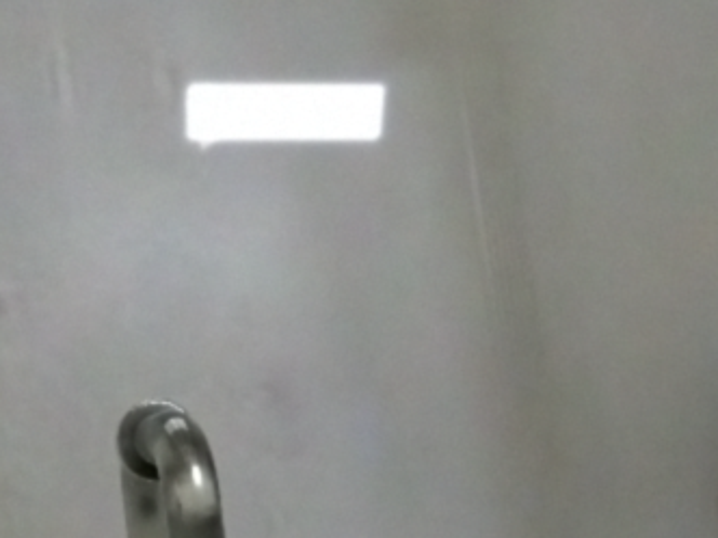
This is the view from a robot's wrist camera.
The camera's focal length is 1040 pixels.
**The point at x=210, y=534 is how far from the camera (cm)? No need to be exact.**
Somewhere near 36 cm.

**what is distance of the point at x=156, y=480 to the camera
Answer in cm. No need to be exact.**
It's 41 cm away.

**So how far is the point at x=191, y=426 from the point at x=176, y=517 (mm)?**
Approximately 35 mm.

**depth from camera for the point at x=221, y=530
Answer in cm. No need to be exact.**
Somewhere near 36 cm.

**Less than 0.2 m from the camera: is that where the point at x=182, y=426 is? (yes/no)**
No.

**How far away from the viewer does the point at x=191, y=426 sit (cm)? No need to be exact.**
The camera is 37 cm from the point at x=191, y=426.

